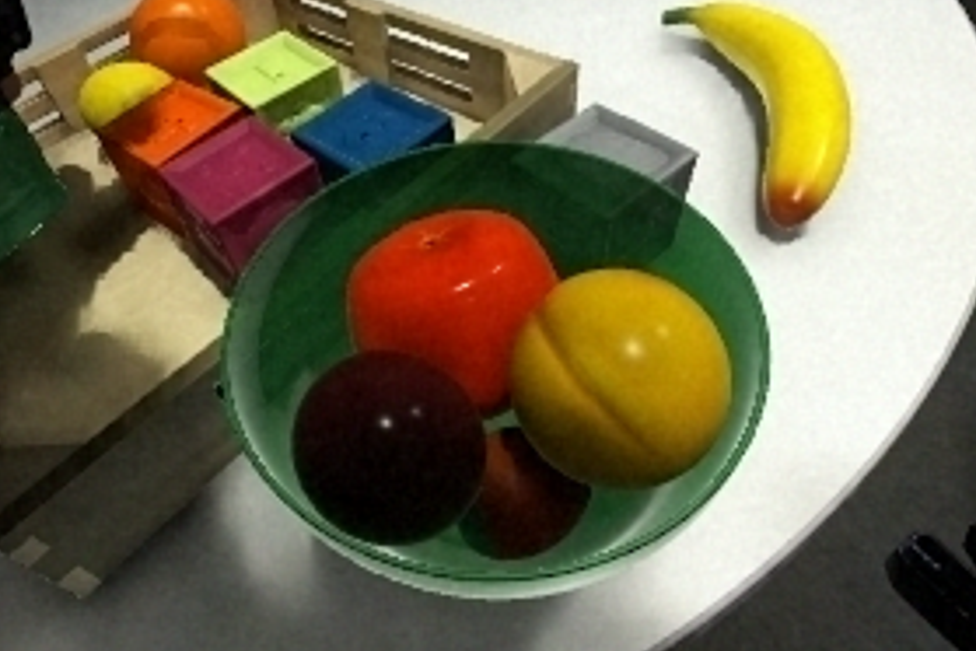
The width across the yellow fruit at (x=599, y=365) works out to 2 inches.
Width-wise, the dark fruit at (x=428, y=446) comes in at 2 inches.
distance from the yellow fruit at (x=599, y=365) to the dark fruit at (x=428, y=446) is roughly 2 inches
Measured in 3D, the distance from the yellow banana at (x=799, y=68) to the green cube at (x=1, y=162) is 15 inches.
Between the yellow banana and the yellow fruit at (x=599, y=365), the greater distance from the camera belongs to the yellow banana.
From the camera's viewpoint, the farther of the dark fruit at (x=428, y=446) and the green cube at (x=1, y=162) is the green cube.
